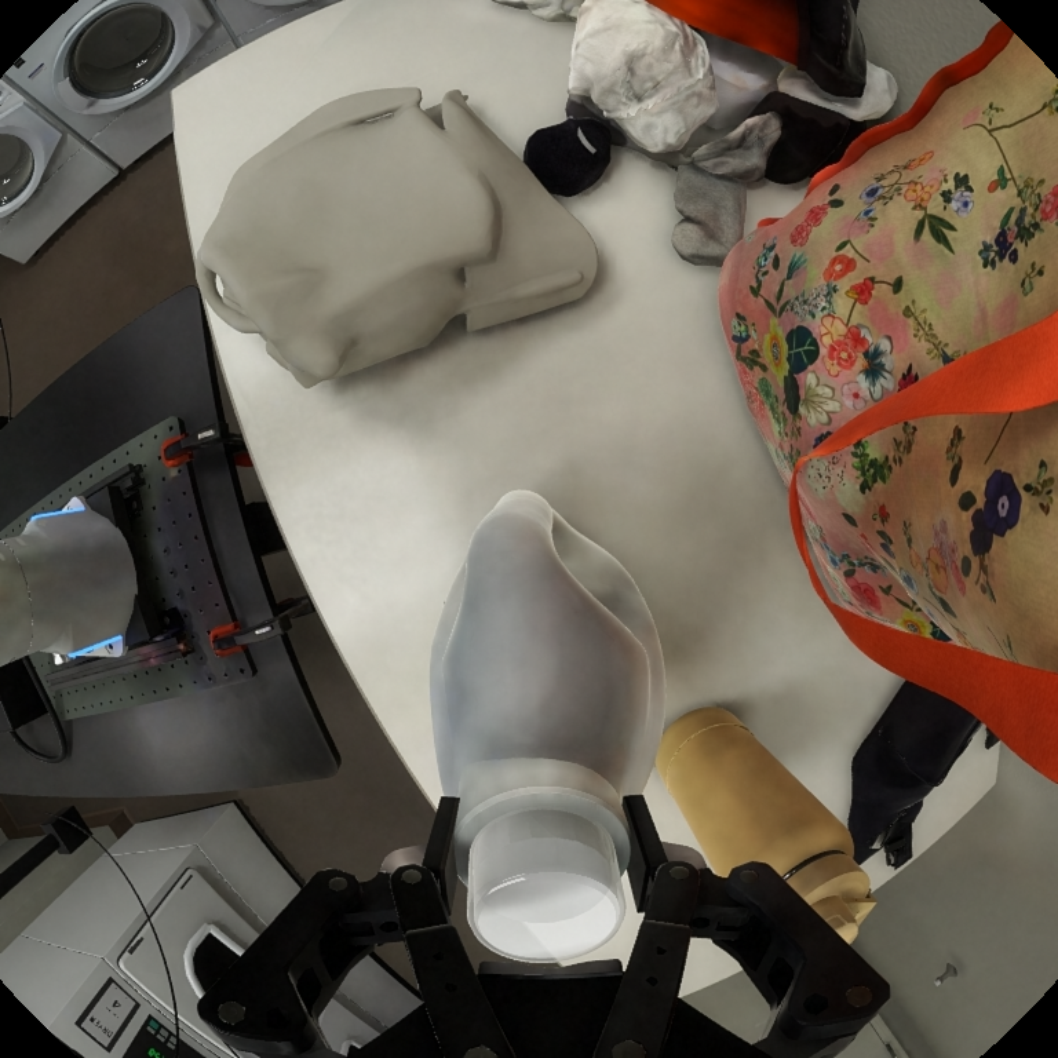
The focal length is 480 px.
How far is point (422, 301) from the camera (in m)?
0.306
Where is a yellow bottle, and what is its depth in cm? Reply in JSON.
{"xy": [701, 762], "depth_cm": 33.4}
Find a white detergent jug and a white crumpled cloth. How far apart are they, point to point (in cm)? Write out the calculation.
White detergent jug: pixel (535, 628), depth ~ 15.4 cm
White crumpled cloth: pixel (624, 73), depth ~ 24.8 cm
Gap across the image ~ 39.5 cm
Depth gap = 24.8 - 15.4 = 9.4 cm
Distance = sqrt(gap across the image**2 + depth gap**2) = sqrt(39.5**2 + 9.4**2) = 40.6 cm
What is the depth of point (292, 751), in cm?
46.0
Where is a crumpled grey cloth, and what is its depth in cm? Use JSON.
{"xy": [748, 148], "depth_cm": 32.2}
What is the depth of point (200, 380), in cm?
42.6
